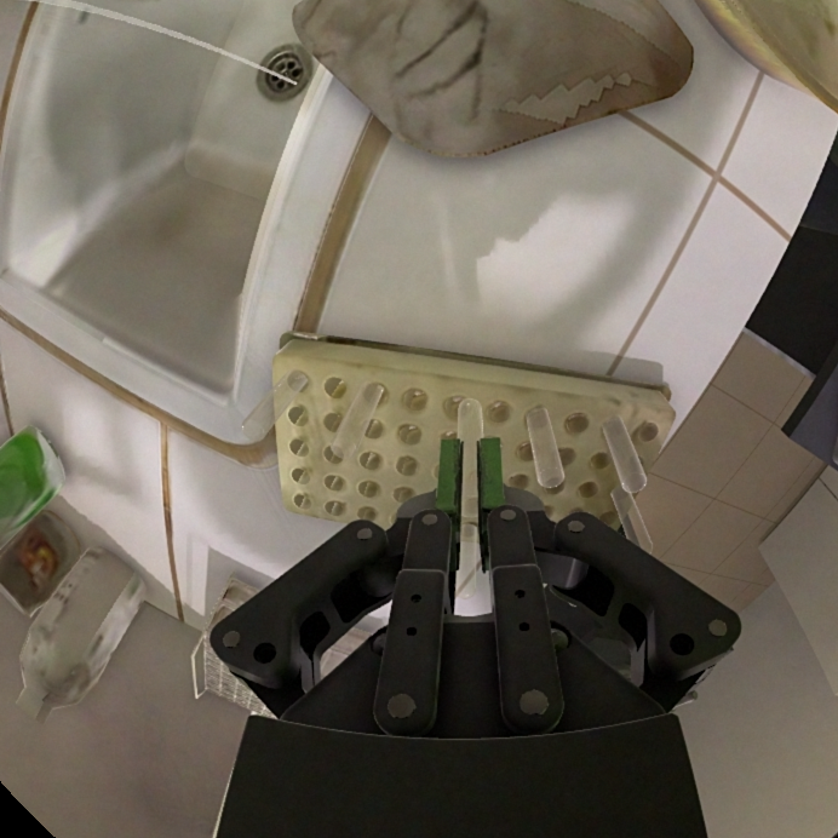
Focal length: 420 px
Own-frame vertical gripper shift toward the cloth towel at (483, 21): up
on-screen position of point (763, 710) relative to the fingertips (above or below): below
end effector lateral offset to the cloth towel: right: 0.5 centimeters
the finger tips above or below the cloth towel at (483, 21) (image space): below
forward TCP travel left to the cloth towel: 5.1 centimeters
